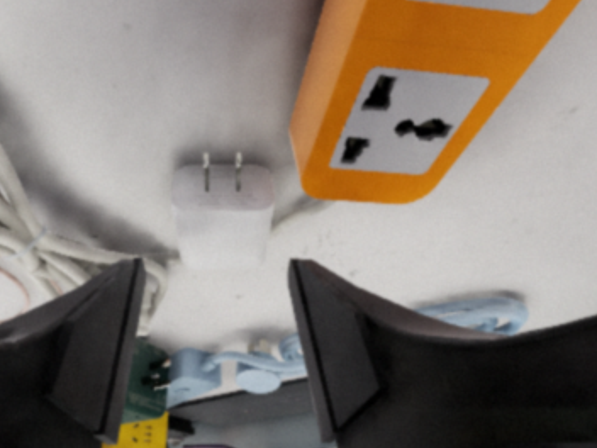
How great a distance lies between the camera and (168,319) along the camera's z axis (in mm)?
266

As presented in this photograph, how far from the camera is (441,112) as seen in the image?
0.12 metres

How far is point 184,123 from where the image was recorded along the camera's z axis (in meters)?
0.14

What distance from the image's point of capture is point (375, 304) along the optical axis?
0.327 ft

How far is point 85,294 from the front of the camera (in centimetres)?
9.1

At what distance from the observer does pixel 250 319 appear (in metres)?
0.28

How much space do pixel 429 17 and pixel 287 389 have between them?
1.344 ft

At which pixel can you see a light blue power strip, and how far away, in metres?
(197, 375), 0.296 metres

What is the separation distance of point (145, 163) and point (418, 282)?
0.636 ft

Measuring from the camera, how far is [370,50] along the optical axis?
0.333 feet

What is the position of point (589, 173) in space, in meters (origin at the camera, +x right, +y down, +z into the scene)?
(0.128, -0.021, 0.203)

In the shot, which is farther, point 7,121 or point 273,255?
point 273,255

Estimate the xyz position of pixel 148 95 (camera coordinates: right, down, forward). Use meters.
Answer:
(-0.057, -0.047, 0.130)

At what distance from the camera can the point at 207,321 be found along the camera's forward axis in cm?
27.6

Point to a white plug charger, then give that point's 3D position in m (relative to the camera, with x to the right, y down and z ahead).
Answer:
[214,235], at (-0.037, 0.005, 0.152)

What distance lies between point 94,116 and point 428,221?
171 mm

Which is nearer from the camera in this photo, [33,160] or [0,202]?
[0,202]

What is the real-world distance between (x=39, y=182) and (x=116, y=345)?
0.09 meters

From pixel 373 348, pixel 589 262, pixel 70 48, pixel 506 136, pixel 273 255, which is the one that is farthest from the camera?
pixel 589 262
